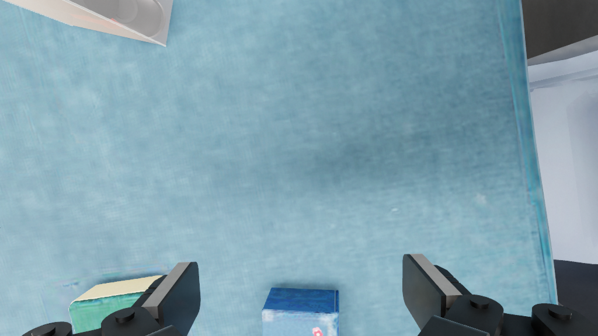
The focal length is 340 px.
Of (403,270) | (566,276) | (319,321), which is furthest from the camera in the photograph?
(566,276)

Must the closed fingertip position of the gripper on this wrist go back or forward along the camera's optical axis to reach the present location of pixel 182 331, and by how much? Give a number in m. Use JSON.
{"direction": "back", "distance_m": 0.028}

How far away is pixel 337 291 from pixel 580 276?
0.54 meters

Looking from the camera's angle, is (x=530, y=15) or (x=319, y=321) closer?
(x=319, y=321)

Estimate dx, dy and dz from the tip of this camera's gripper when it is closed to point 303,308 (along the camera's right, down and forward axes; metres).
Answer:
(0.003, 0.053, 0.091)

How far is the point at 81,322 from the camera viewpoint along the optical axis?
10.27 inches

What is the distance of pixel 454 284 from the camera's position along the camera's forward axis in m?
0.12

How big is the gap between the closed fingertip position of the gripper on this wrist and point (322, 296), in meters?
0.12

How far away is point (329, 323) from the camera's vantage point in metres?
0.23

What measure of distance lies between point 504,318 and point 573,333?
18mm

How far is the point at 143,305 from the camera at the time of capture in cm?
10.4

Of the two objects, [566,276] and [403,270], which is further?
[566,276]

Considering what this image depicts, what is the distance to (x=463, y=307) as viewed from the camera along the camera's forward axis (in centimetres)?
9.5

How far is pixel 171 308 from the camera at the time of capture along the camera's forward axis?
0.361ft

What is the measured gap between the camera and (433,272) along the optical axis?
12.0cm

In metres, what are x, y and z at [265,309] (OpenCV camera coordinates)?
(-0.024, 0.099, 0.237)

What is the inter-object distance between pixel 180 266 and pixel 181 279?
12mm

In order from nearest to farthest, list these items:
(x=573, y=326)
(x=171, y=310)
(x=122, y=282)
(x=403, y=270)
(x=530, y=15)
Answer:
(x=573, y=326) < (x=171, y=310) < (x=403, y=270) < (x=122, y=282) < (x=530, y=15)

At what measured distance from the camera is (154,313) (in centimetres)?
10.3

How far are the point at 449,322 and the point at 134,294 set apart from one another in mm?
242

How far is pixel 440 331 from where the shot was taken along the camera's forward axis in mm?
77

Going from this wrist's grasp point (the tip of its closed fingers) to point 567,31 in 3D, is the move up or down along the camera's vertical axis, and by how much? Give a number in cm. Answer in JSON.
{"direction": "up", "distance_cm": 20.6}

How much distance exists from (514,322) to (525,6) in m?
0.53

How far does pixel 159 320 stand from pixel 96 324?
0.675ft

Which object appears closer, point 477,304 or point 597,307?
point 477,304

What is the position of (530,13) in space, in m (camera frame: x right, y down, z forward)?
(0.316, -0.211, 0.461)

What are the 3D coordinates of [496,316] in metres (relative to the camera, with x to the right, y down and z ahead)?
(0.053, 0.040, 0.090)
